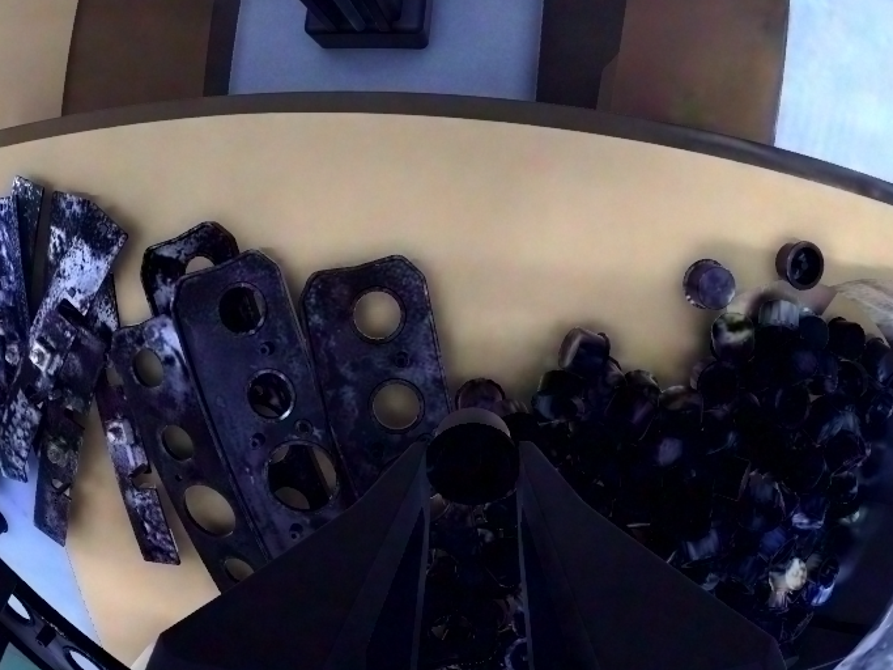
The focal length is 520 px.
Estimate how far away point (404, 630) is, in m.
0.088
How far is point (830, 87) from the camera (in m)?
0.320
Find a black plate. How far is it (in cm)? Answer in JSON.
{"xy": [394, 360], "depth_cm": 19.9}
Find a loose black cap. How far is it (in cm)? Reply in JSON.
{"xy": [462, 470], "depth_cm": 12.0}
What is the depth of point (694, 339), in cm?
20.5
